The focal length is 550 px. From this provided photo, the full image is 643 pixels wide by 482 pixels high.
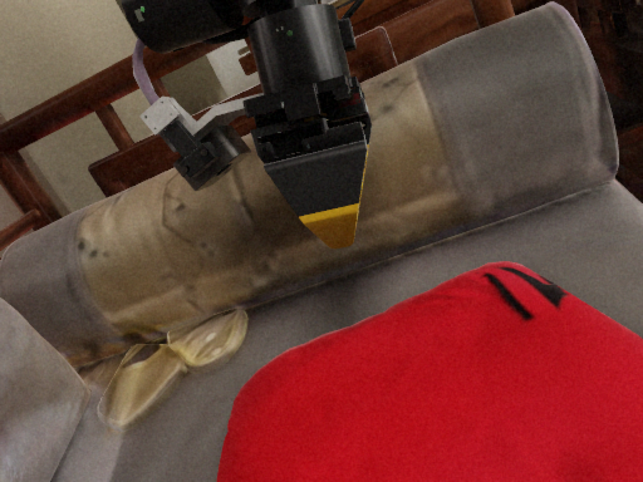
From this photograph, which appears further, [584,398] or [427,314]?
[427,314]

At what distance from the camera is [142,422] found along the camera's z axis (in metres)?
0.43

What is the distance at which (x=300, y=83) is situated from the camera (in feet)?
1.06

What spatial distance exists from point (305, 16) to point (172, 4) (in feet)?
0.28

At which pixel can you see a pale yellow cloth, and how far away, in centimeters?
(187, 347), 49.8 centimeters

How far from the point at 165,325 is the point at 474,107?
1.149ft

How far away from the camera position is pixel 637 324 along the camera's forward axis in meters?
0.30

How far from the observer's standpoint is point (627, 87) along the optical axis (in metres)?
0.95

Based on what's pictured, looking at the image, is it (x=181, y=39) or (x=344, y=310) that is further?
(x=344, y=310)

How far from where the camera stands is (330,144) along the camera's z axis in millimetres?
316

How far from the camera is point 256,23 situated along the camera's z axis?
12.84 inches

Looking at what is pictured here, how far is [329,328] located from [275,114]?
185 mm

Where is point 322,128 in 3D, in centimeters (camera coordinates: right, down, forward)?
(0.0, -6.4, 31.3)

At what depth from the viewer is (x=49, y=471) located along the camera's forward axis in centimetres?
40.7

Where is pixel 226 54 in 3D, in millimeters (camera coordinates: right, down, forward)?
(-278, -547, 1613)

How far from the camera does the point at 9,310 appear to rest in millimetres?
400

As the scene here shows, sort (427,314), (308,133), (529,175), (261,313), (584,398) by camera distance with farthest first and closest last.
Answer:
(261,313), (529,175), (427,314), (308,133), (584,398)

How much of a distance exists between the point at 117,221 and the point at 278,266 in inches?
6.37
